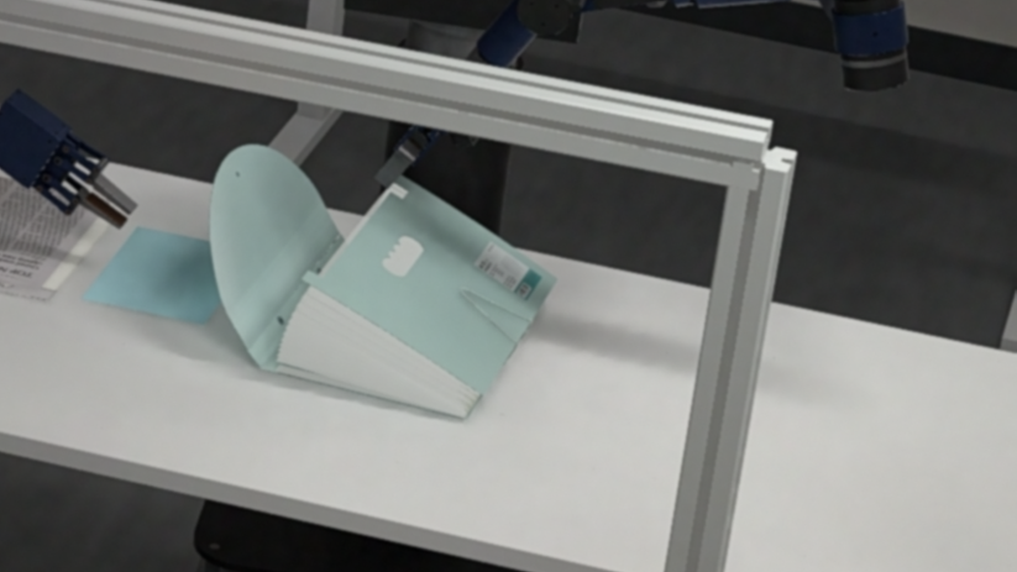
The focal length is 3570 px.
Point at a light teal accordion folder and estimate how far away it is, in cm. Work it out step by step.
Pixel: (365, 309)
Edge pixels: (210, 242), (532, 322)
Size in pixels = sqrt((532 - 210)**2 + (322 - 242)**2) = 332 px
True size ~ 39.0 cm
Distance = focal length * true size / size in pixels = 3570 * 39.0 / 332 = 419.4 cm
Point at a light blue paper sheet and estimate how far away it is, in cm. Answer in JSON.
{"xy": [132, 279], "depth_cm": 419.7}
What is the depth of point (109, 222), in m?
4.195
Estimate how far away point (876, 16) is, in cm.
393.9
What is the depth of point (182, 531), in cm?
522.9
